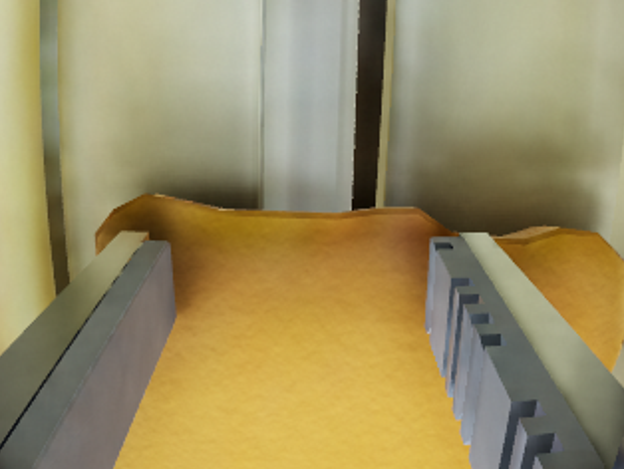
Query: I'd like the distance from the camera to the point at 259,78.
[A] 185 mm
[B] 86 mm
Result: B
Query: Does the point at 96,269 sit beyond the 100 mm mark from the camera?
[A] Yes
[B] No
Result: B
Query: What margin of depth does the point at 219,167 have over the point at 36,390?
[A] 47 mm
[B] 75 mm
Result: A
Query: what is distance of the point at 394,74 to the camera
[A] 163 mm
[B] 86 mm
Result: B
Query: The point at 301,289 to the point at 219,167, how far?
[A] 13 mm
[B] 23 mm
Result: B
Query: Judging from the image, how far is the point at 285,267 from the point at 394,74?
[A] 10 mm
[B] 31 mm
[C] 17 mm
[D] 56 mm
Result: B
Query: Tell me how far into the scene the point at 301,289 sits, measured from the camera.
[A] 78 mm
[B] 154 mm
Result: A
